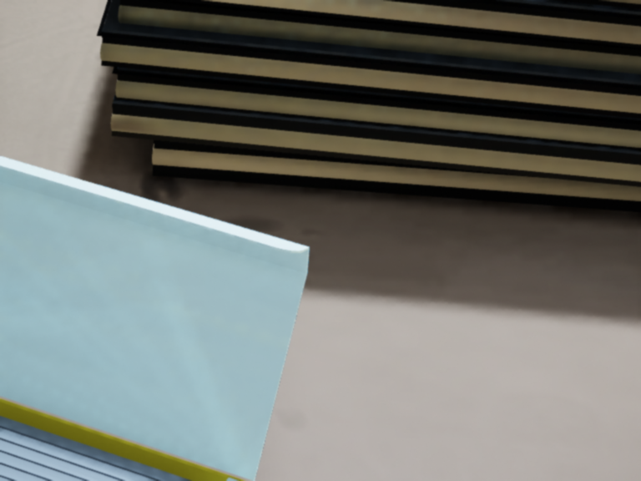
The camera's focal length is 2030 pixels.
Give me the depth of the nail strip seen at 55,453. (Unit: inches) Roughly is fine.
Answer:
18
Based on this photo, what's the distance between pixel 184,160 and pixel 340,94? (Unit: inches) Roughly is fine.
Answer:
2
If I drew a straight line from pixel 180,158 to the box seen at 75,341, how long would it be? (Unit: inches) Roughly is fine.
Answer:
6
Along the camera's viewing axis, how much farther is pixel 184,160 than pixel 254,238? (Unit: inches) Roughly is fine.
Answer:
6
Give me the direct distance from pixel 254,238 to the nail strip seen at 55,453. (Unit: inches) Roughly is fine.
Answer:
3
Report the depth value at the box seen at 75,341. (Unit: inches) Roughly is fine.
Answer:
19
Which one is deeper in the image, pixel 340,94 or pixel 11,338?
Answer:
pixel 340,94
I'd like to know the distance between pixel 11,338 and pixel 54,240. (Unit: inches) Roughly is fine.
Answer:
1
